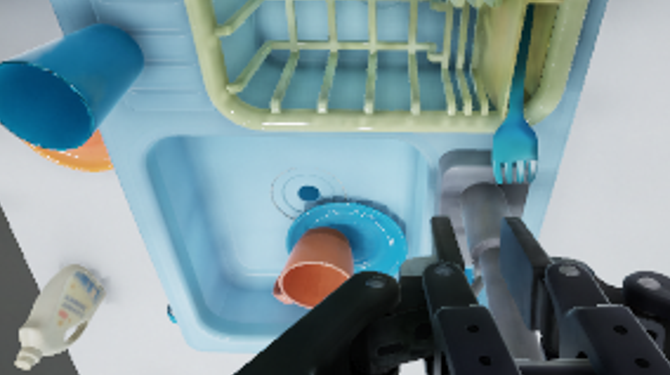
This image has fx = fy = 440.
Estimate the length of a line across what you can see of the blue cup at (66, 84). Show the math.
Real size ≈ 4.1 cm
Edge pixels: (49, 42), (89, 138)
Size in pixels = √((89 - 49)² + (138 - 42)²) = 104 px
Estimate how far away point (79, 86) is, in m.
0.171
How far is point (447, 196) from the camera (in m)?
0.253
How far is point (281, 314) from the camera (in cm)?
37.5
